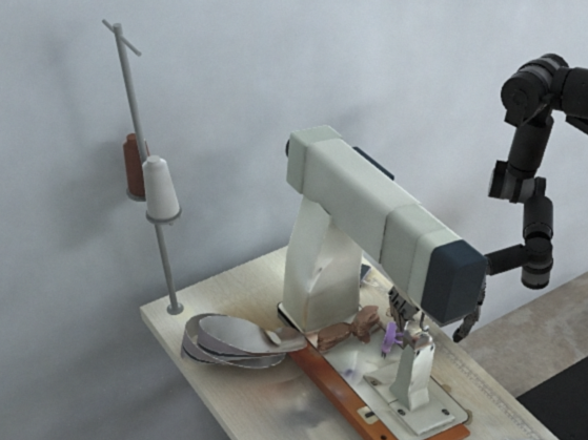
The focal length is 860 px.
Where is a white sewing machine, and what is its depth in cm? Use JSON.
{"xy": [424, 252], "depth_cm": 158.9}
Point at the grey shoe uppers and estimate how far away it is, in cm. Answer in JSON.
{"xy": [254, 339], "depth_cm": 194.8}
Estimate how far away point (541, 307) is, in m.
3.260
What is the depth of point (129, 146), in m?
1.787
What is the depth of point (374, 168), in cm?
176.9
